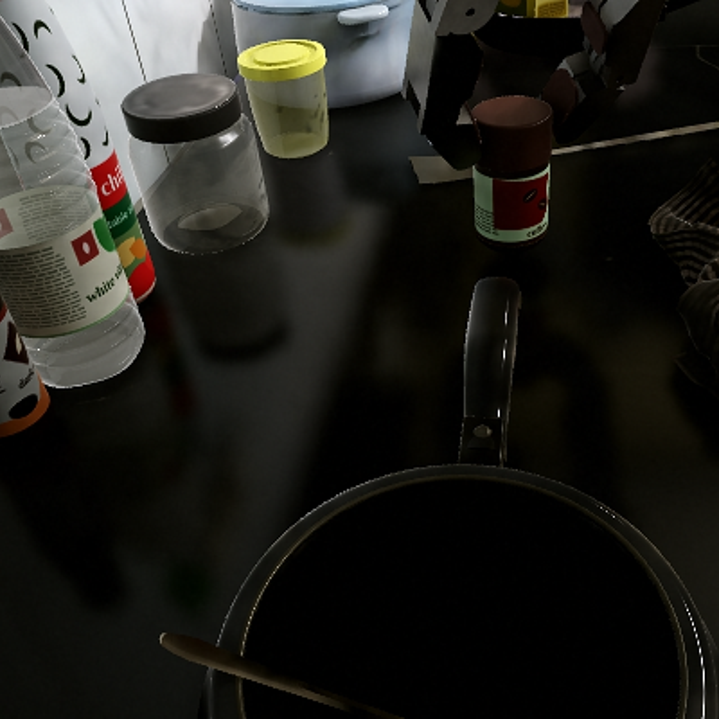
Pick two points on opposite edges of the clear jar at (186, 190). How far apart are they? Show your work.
Physical span ≈ 9.3 cm
Opposite edges: (142, 200), (262, 175)
Apparent span = √((262 - 142)² + (200 - 175)²) = 123 px
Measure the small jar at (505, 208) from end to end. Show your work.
Physical span ≈ 5.1 cm
Opposite edges: (474, 209), (548, 207)
Apparent span = √((548 - 474)² + (209 - 207)²) = 74 px
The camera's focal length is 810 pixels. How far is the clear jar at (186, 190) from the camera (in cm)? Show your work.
Distance = focal length × physical span / apparent span = 810 × 9.3 / 123 = 61.2 cm
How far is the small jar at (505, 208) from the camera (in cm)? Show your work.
Distance = focal length × physical span / apparent span = 810 × 5.1 / 74 = 55.8 cm
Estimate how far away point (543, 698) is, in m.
0.328
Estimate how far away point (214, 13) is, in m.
0.876
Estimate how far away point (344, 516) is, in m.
0.325
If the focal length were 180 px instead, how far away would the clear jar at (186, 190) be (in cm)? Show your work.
Distance = focal length × physical span / apparent span = 180 × 9.3 / 123 = 13.6 cm
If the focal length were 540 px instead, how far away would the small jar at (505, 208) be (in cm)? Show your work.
Distance = focal length × physical span / apparent span = 540 × 5.1 / 74 = 37.2 cm
